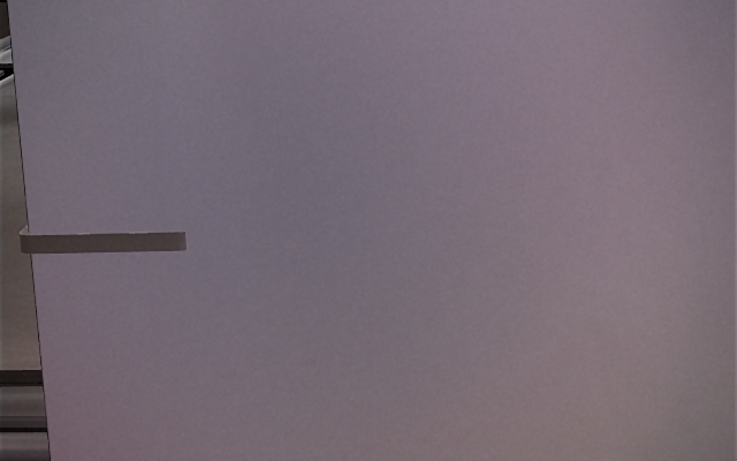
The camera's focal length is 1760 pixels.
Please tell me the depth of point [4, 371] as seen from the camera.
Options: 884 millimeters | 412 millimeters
412 millimeters
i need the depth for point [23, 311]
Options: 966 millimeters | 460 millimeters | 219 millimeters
460 millimeters
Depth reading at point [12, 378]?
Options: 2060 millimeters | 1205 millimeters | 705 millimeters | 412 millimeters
412 millimeters
